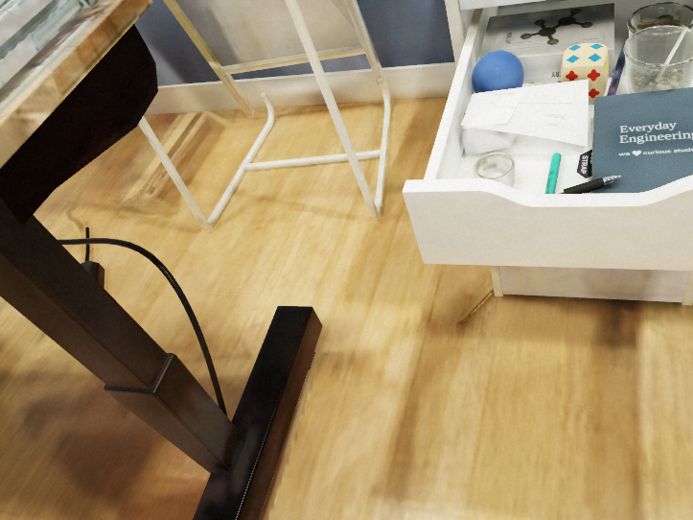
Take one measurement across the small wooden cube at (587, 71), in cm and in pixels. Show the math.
Real span ~ 5.4 cm
Endpoints: (560, 71), (608, 71)
Span in the image = 608 - 560 = 48 px
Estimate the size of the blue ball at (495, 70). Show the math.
Real span ~ 6.3 cm
Endpoints: (471, 73), (523, 67)
Span in the image = sqrt((523 - 471)**2 + (73 - 67)**2) = 52 px
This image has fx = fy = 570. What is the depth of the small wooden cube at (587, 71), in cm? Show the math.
Depth = focal length * real span / span in the image = 570 * 5.4 / 48 = 64.1 cm
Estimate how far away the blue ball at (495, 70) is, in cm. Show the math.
Depth = focal length * real span / span in the image = 570 * 6.3 / 52 = 69.1 cm
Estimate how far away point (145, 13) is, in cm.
174.0
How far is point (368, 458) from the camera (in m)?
1.008
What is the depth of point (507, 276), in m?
1.107
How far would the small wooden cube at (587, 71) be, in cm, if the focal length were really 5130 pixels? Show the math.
Depth = focal length * real span / span in the image = 5130 * 5.4 / 48 = 577.1 cm
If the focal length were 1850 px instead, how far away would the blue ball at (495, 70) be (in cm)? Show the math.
Depth = focal length * real span / span in the image = 1850 * 6.3 / 52 = 224.1 cm
